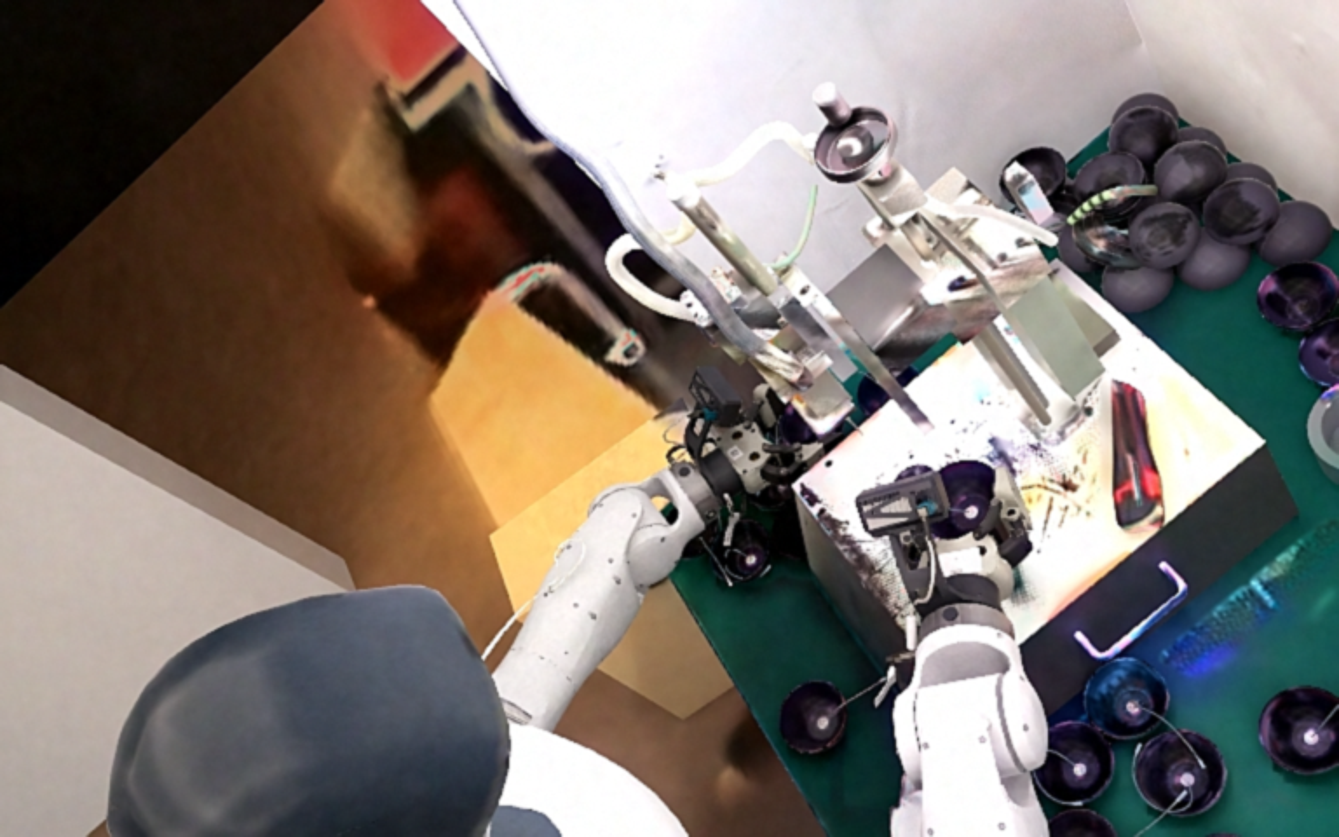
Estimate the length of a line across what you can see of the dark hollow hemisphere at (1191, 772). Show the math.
True size ≈ 7.6 cm
Opposite edges: (1136, 772), (1225, 772)
Apparent size = 1225 - 1136 = 89 px
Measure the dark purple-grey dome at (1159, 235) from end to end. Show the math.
True size ≈ 7.4 cm
Opposite edges: (1128, 235), (1201, 235)
Apparent size = 1201 - 1128 = 73 px
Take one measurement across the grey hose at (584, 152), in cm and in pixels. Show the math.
True size ≈ 36.3 cm
Opposite edges: (455, 6), (785, 378)
Apparent size = √((785 - 455)² + (378 - 6)²) = 497 px
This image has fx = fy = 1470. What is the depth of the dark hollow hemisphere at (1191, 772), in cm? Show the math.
Distance from the camera = focal length · true size / apparent size = 1470 · 7.6 / 89 = 125.5 cm
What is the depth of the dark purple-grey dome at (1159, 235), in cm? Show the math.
Distance from the camera = focal length · true size / apparent size = 1470 · 7.4 / 73 = 149.0 cm
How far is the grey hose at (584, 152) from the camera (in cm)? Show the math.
Distance from the camera = focal length · true size / apparent size = 1470 · 36.3 / 497 = 107.4 cm
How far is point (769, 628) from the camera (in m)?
1.651
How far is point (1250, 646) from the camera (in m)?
1.366
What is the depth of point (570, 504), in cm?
223.5
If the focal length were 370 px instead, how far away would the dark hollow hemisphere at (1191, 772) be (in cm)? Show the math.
Distance from the camera = focal length · true size / apparent size = 370 · 7.6 / 89 = 31.6 cm
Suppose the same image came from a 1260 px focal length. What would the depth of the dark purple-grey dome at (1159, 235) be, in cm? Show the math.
Distance from the camera = focal length · true size / apparent size = 1260 · 7.4 / 73 = 127.7 cm
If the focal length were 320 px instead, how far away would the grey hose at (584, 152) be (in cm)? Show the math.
Distance from the camera = focal length · true size / apparent size = 320 · 36.3 / 497 = 23.4 cm
